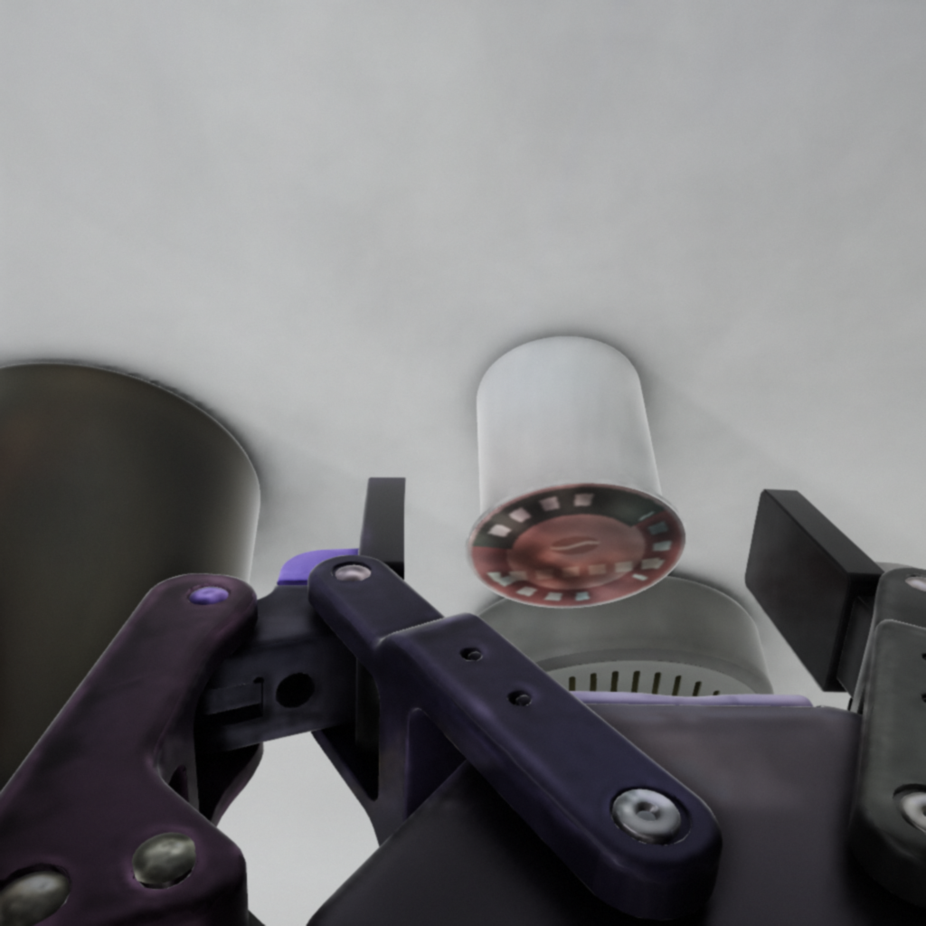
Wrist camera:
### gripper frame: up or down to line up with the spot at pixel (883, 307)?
up

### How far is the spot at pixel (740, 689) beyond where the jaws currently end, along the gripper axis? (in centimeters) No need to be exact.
6

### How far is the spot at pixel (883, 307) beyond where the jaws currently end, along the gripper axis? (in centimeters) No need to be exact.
3

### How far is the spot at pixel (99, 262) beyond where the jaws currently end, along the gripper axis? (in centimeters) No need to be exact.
3

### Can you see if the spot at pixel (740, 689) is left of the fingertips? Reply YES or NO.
NO

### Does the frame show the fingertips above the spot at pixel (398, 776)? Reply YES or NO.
YES

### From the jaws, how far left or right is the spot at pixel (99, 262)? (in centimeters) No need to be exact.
10 left

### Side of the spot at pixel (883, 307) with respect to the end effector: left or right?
right

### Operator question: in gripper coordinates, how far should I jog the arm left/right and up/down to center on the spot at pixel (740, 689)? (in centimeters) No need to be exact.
7 right, 9 down

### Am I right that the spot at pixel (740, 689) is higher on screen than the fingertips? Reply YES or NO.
NO

